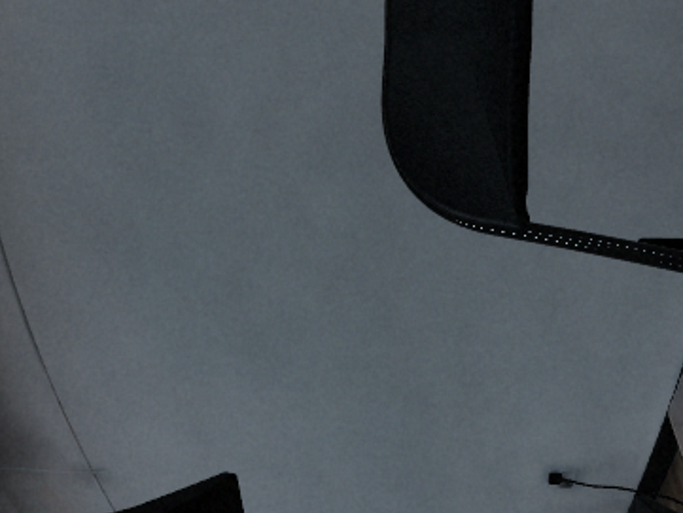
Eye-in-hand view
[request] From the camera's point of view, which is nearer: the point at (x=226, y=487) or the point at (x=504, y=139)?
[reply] the point at (x=226, y=487)
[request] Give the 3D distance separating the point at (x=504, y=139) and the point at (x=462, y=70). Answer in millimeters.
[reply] roughly 93 millimetres
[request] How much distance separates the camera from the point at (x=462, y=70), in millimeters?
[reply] roughly 545 millimetres
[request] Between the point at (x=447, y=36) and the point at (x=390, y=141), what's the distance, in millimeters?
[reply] roughly 143 millimetres
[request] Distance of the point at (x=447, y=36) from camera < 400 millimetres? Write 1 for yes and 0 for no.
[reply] 0
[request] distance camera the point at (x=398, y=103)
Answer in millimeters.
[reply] roughly 603 millimetres
